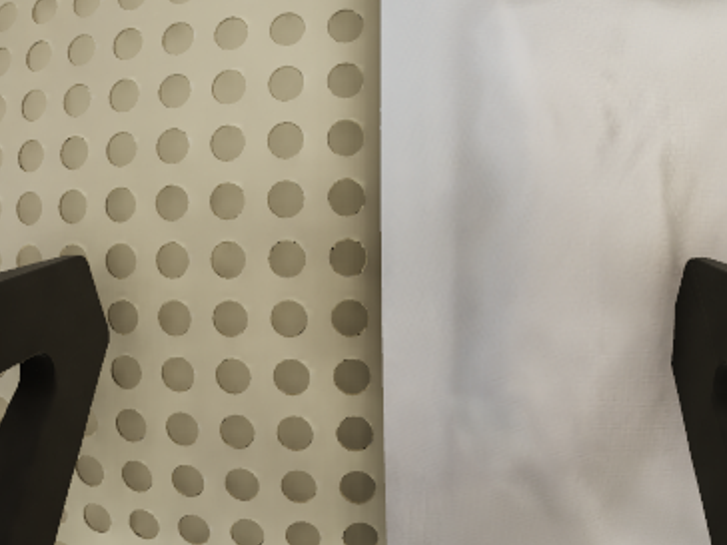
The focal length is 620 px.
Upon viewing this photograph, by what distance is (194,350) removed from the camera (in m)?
0.10

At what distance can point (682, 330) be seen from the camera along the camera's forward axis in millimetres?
73

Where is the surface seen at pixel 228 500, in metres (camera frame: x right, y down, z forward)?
(-0.024, 0.041, 0.104)

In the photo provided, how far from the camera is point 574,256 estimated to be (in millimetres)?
79

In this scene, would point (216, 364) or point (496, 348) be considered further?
point (216, 364)

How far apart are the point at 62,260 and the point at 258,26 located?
0.05 metres

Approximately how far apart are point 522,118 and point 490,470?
0.163 feet

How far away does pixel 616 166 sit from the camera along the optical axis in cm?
7.7

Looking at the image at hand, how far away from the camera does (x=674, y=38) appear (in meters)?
0.07

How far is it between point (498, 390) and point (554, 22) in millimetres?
52

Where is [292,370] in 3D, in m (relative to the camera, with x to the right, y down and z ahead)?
(-0.012, 0.016, 0.103)

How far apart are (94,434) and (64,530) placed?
0.078 feet

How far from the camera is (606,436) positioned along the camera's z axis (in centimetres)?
8.0

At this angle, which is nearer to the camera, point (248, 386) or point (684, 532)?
point (684, 532)

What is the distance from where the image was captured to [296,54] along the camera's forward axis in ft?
0.33

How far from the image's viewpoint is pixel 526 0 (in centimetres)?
8.0

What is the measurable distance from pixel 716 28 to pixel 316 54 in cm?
6.4

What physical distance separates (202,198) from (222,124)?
13 millimetres

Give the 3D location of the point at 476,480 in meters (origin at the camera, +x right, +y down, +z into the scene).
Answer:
(0.016, 0.030, 0.086)

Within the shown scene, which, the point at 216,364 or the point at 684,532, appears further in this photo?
the point at 216,364

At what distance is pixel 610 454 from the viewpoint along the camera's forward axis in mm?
80
